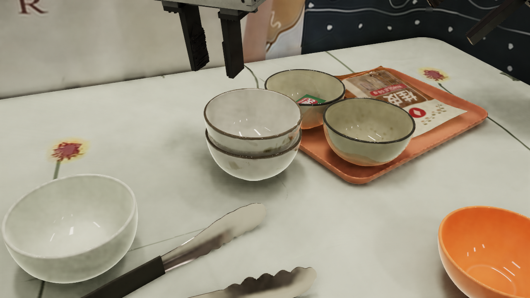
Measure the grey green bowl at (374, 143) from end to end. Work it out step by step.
True size ≈ 10.7 cm
Edge pixels: (324, 131), (414, 131)
Apparent size = 414 − 324 = 90 px
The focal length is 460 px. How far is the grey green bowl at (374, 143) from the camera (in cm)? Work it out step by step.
Distance = focal length × true size / apparent size = 460 × 10.7 / 90 = 54.7 cm
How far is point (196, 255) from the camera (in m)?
0.456
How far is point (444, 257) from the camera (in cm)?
40.6
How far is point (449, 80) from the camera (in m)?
0.822
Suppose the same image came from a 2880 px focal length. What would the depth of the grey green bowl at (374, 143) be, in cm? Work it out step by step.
Distance = focal length × true size / apparent size = 2880 × 10.7 / 90 = 342.4 cm
